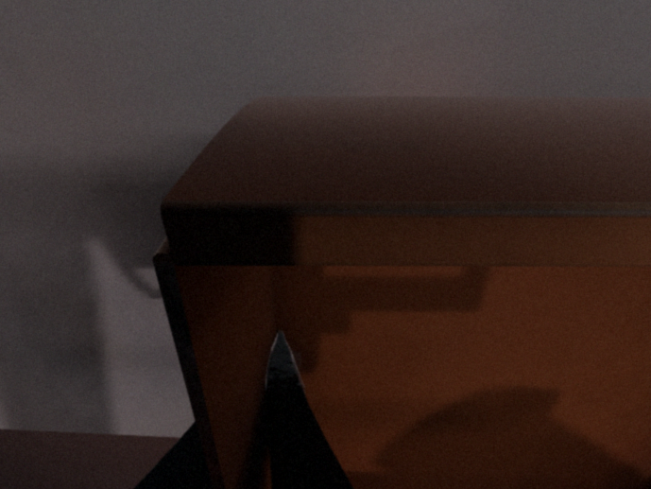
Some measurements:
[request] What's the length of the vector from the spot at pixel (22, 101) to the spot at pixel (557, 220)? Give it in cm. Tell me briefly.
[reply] Between the spot at pixel (22, 101) and the spot at pixel (557, 220), the distance is 16.5 cm.
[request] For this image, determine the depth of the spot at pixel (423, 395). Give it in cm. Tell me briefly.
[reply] Seen from the camera, the spot at pixel (423, 395) lies at a depth of 13.2 cm.
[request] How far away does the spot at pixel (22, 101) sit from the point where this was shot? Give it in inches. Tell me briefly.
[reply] In camera coordinates, the spot at pixel (22, 101) has a depth of 4.7 in.
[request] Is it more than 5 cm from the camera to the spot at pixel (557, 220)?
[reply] No.
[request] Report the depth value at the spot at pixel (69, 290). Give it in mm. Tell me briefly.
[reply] From the lens, the spot at pixel (69, 290) is about 165 mm away.
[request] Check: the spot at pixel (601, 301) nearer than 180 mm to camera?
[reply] Yes.
